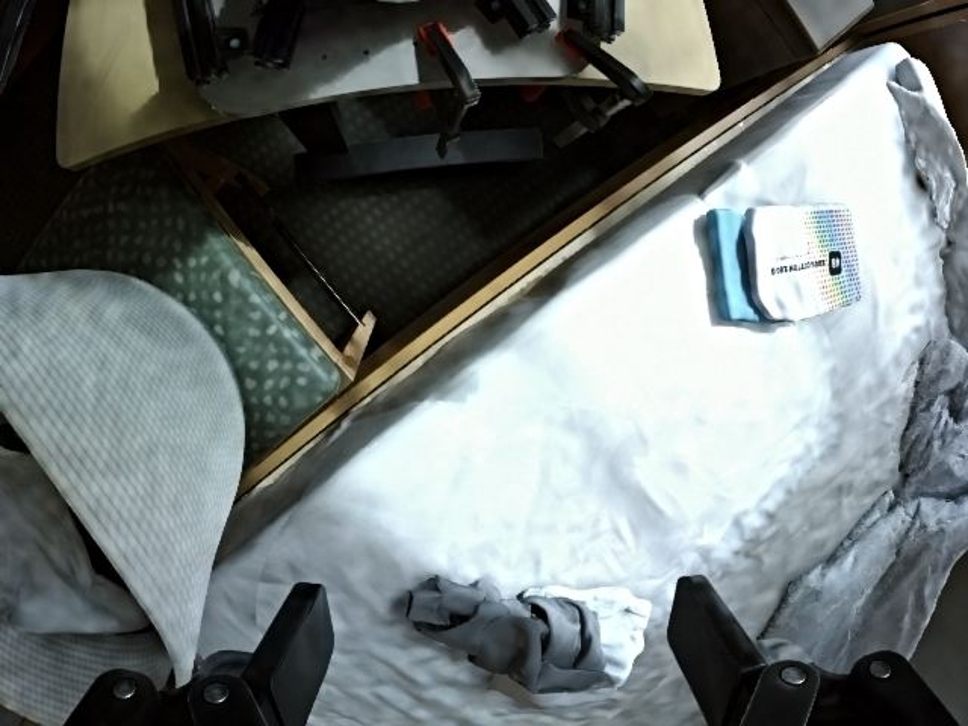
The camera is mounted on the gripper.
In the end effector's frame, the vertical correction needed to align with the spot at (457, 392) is 3.7 centimetres down.
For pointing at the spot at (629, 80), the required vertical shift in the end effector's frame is up.
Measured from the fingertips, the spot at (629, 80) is 41.3 centimetres away.
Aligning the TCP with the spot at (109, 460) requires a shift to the left.
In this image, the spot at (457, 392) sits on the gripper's left.
